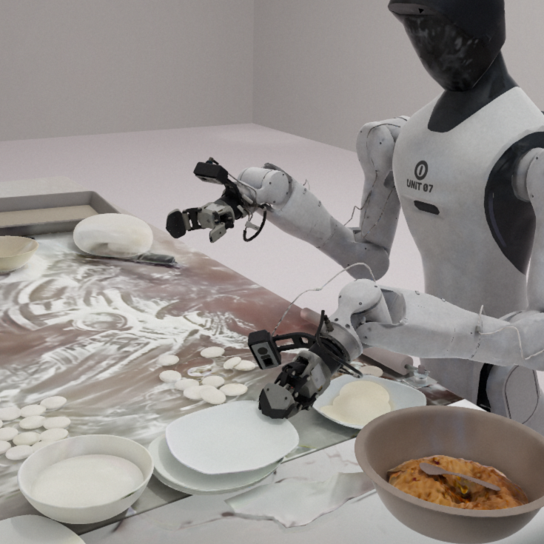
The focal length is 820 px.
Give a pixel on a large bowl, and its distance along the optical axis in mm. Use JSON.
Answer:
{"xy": [536, 459], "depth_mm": 1152}

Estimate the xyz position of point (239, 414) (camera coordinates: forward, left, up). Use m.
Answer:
(1.288, 0.051, -0.224)

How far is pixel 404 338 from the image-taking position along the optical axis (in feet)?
4.418

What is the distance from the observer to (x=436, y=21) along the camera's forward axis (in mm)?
1439

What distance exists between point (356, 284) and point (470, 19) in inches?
20.13

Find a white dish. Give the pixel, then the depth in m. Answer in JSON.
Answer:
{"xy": [62, 494], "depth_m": 1.105}

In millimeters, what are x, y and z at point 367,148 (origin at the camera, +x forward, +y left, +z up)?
(1790, -208, 269)

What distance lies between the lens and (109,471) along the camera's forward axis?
3.789ft

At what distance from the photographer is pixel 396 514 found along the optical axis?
1.070 m

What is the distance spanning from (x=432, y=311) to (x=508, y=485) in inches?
13.15

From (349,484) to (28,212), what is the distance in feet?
5.449

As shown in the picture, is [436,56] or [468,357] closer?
[468,357]

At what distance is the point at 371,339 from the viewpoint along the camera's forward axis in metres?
1.347

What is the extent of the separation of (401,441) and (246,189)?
0.757 meters

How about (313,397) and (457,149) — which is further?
(457,149)

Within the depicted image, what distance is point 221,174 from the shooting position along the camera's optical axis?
5.538 ft

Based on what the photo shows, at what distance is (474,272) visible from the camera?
5.243 feet

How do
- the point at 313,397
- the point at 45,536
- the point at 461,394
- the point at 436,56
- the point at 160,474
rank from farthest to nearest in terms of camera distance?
the point at 461,394 > the point at 436,56 > the point at 313,397 > the point at 160,474 > the point at 45,536

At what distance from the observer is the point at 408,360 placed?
1.522 meters
